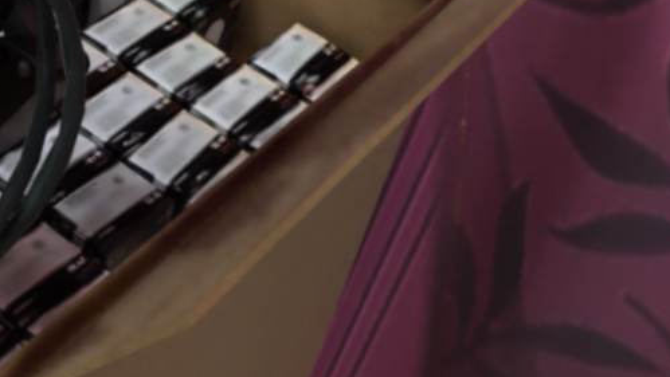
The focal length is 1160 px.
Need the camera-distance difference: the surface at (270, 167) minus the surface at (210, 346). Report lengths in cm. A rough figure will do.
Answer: -9
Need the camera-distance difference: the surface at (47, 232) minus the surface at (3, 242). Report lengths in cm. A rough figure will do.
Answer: 23
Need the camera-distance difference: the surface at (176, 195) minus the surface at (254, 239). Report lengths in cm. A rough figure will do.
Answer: 22
